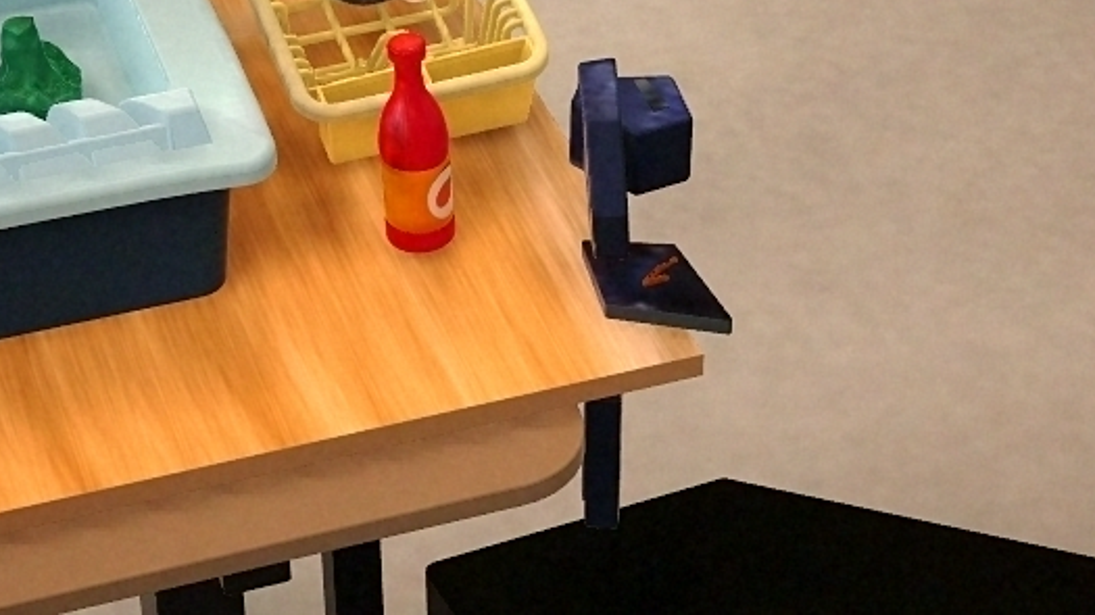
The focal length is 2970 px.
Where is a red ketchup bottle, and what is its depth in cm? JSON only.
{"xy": [422, 163], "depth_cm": 136.6}
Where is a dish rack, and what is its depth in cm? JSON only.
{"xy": [476, 103], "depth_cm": 145.4}
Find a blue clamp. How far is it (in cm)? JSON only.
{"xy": [622, 111], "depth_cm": 136.7}
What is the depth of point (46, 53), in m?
1.436
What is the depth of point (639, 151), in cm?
136.0
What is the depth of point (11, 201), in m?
1.293
